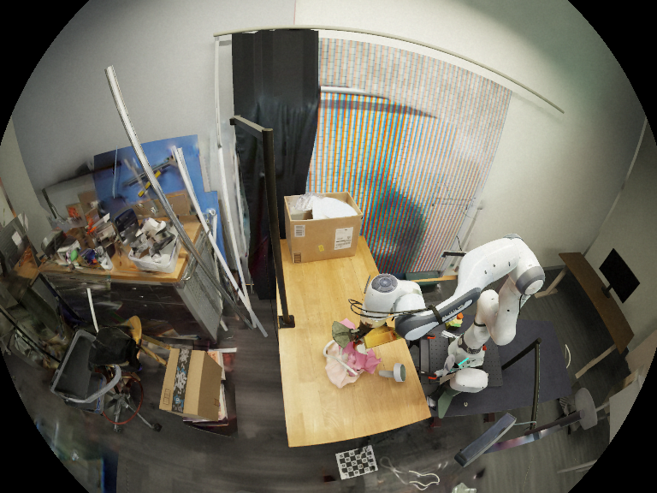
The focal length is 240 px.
Q1. Need to know the nearer one: the taped cardboard box at x=190, y=367 or the spot at x=269, y=345.
A1. The taped cardboard box at x=190, y=367.

Q2. Find the distance between the spot at x=244, y=208 and the camera.
A2. Approx. 174.3 centimeters.

Q3. i need the depth for the pale pink cloth at x=338, y=377
A3. Approx. 85.7 centimeters.

